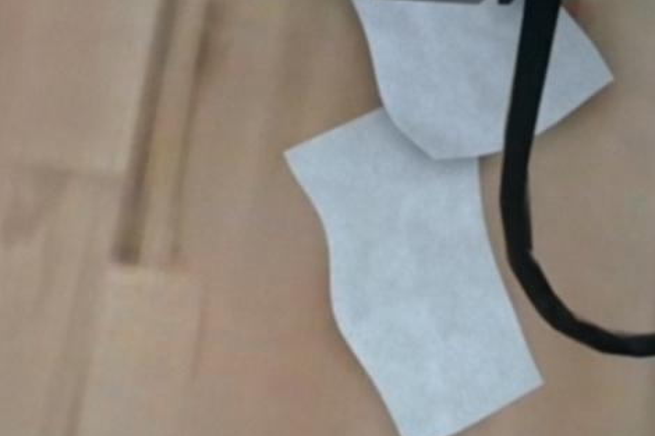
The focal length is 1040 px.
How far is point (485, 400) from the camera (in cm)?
33.0
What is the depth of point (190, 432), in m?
0.339
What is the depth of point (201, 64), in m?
0.359
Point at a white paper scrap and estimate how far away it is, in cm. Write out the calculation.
Pixel: (442, 375)
Endpoints: (367, 114), (465, 427)
Apparent size = sqrt((465 - 367)^2 + (427 - 114)^2) = 328 px
Physical size: about 10.7 cm
Distance from the camera = focal length * physical size / apparent size = 1040 * 10.7 / 328 = 33.9 cm
